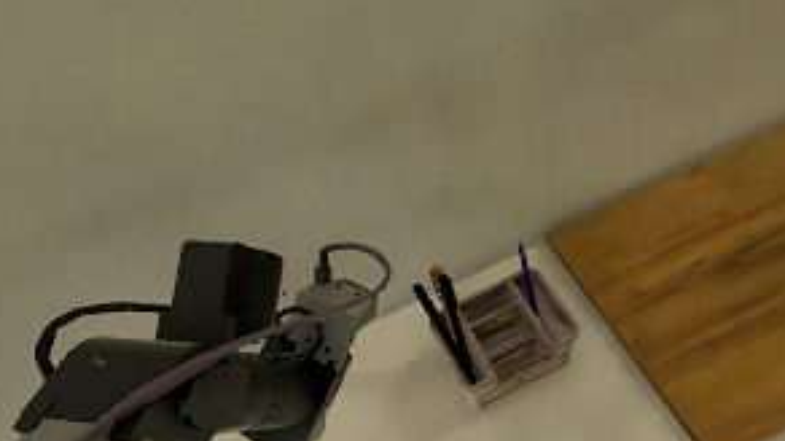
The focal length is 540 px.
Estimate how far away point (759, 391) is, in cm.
57.7
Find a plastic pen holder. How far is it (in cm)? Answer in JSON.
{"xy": [496, 337], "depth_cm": 63.1}
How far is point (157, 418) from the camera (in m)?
0.264
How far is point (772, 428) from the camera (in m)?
0.556
